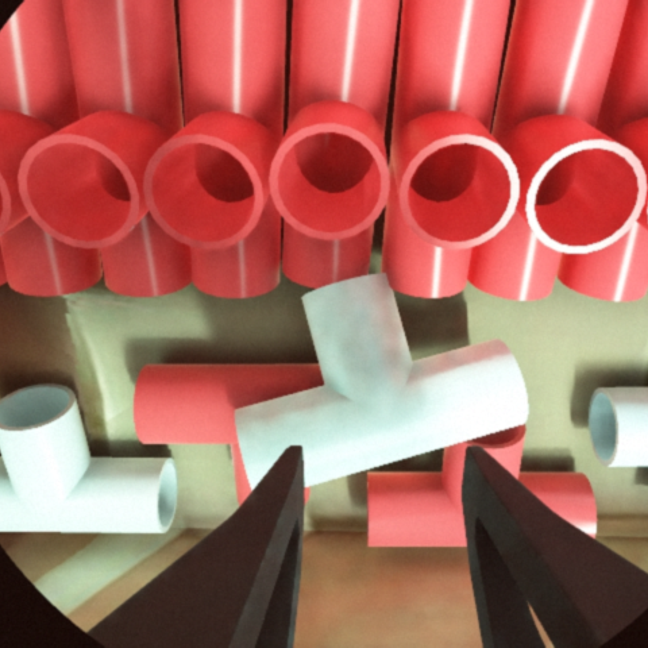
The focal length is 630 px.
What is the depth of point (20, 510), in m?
0.20
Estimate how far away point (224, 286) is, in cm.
15.8
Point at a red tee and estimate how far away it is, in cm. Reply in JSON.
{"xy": [330, 245], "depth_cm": 15.3}
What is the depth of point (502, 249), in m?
0.15
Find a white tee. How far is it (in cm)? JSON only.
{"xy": [424, 396], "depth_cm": 15.5}
